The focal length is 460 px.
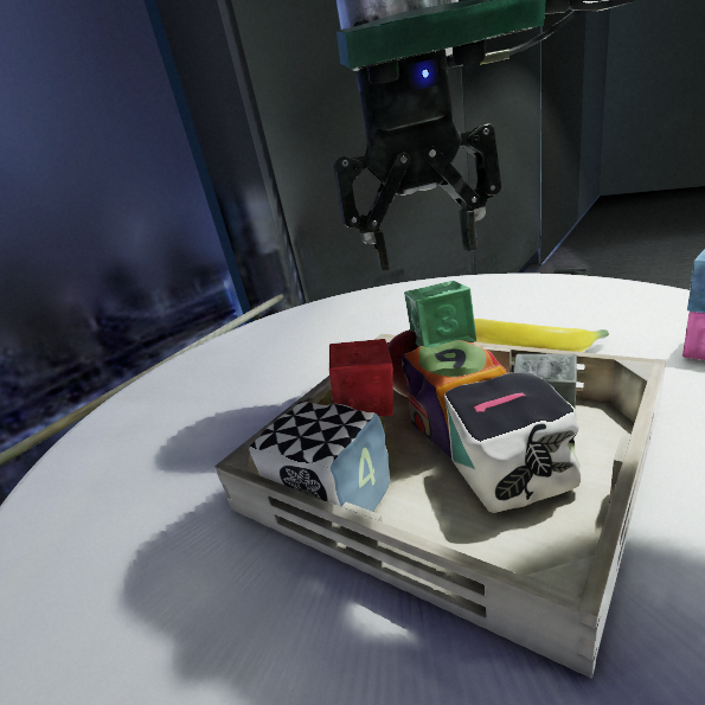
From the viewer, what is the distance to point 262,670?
0.275 m

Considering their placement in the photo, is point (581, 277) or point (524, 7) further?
point (581, 277)

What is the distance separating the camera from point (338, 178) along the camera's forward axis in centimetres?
41.6

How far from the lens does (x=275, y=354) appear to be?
28.62 inches

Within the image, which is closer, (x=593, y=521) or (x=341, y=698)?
(x=341, y=698)

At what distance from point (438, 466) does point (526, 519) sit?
0.092m

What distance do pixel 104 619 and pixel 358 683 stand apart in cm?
20.3

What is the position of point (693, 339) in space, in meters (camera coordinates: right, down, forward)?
(0.356, -0.011, 0.497)

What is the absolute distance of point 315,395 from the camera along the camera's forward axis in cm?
47.7

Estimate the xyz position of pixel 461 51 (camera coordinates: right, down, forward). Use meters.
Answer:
(0.075, -0.206, 0.338)

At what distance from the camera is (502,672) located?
0.252 meters

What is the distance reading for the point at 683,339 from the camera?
544mm

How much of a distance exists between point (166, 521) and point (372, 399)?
0.736ft

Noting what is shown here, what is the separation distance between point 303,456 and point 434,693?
164 millimetres

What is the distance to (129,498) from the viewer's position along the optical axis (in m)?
0.459

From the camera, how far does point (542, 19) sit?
1.067 ft

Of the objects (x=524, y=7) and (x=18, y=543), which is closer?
(x=524, y=7)

